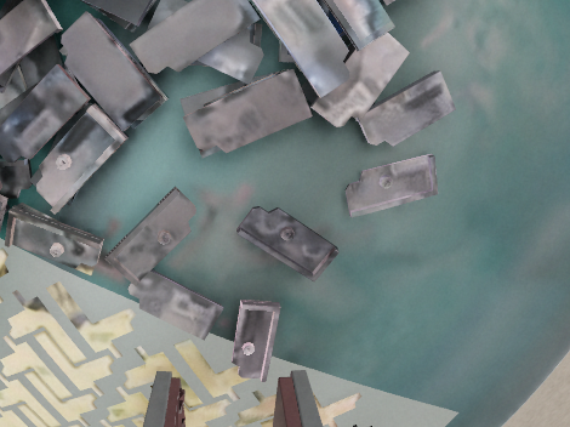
From the camera, how far is point <184, 118>?
Answer: 0.068m
Checking: how far is point <180, 397> from point <123, 242>?
Answer: 0.037m
How far is point <313, 260> from where the picture was taken?
Answer: 0.090m
How far is point <313, 260> to point <184, 118>?
Answer: 0.042m
How far is point <252, 91> from me, looking through this camera?
Answer: 0.068m
How far off is point <312, 0> from whoever took this picture?
Answer: 0.064m
what's the real distance point <44, 306> to point <312, 0>
Answer: 0.089m
